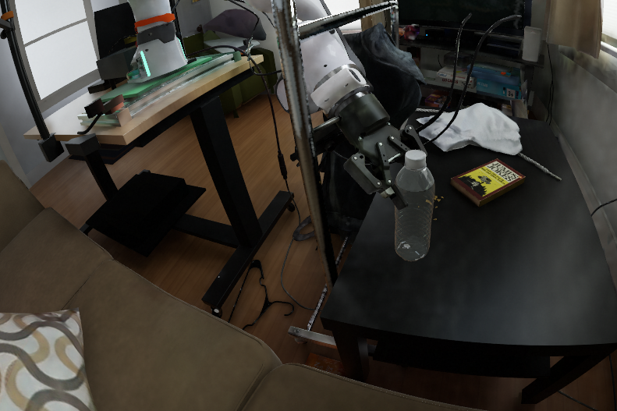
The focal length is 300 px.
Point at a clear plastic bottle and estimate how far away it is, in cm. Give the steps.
Pixel: (409, 224)
Endpoints: (394, 213), (432, 213)
Size in pixels = 432 − 394 = 38 px
Physical size ≈ 5.9 cm
Depth = focal length × physical size / size in pixels = 300 × 5.9 / 38 = 46.6 cm
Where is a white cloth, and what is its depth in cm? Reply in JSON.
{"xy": [472, 122], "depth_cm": 88.1}
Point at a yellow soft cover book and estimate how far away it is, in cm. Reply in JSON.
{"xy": [476, 184], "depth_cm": 69.4}
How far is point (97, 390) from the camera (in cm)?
32.0
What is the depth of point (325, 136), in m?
0.49
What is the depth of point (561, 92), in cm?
155.1
